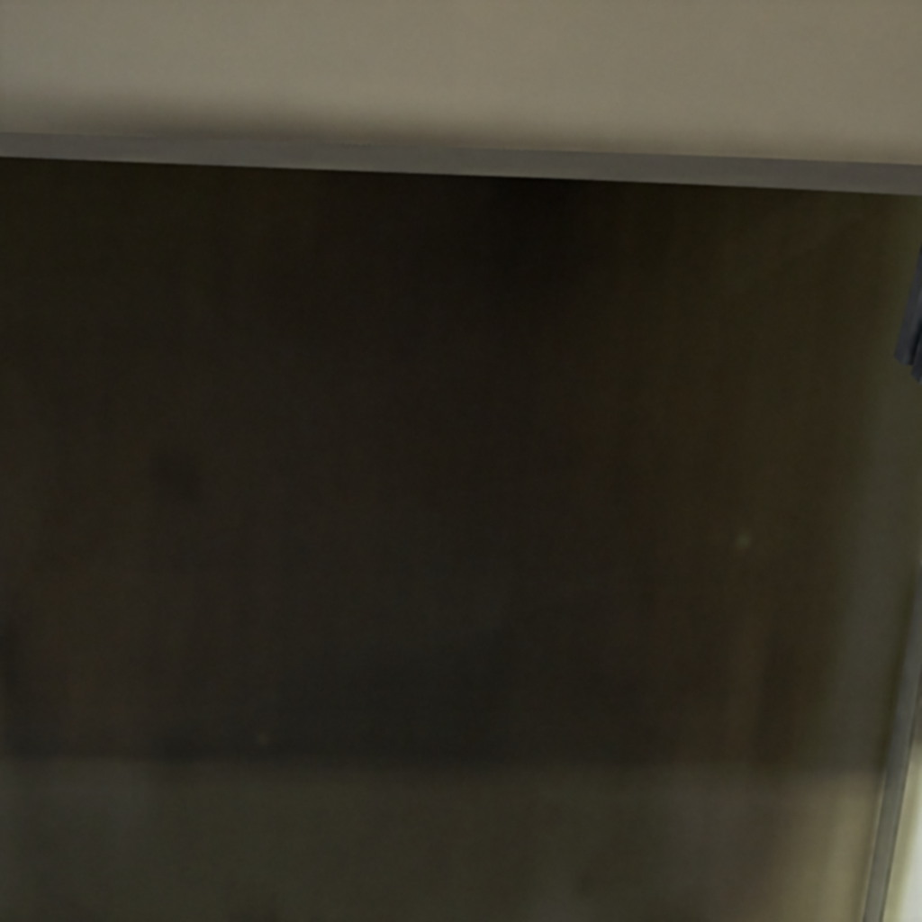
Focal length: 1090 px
Are the gripper fingertips closer than 10 centimeters to point (184, 770)?

no

Exercise: find the lateral displacement from the fingertips to point (112, 749).

left: 7.7 centimeters

Q: how far are the fingertips from point (734, 715)?

20.6 centimeters

Vertically, in the tool's frame, how far is it from the tool tip's line to point (112, 749)?

down: 15.9 centimeters

Estimate the camera's range to point (112, 749).

26.7 centimeters

